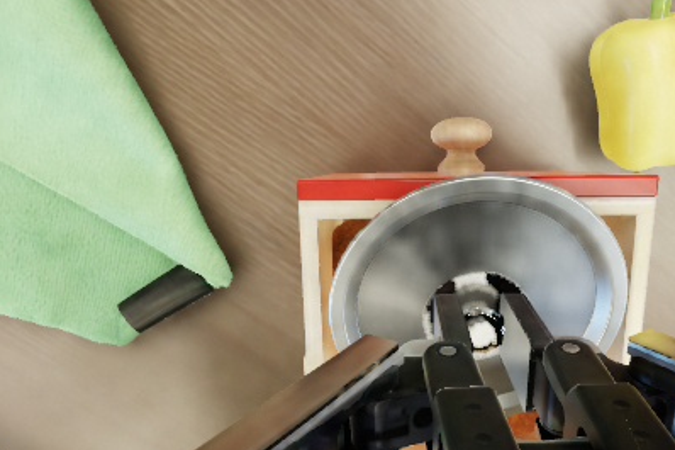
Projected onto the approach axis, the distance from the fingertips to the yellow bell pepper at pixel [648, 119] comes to 6 centimeters.
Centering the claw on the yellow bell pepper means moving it 7 centimeters to the right and 6 centimeters up.
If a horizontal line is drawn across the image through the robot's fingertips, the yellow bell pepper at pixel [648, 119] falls above it.
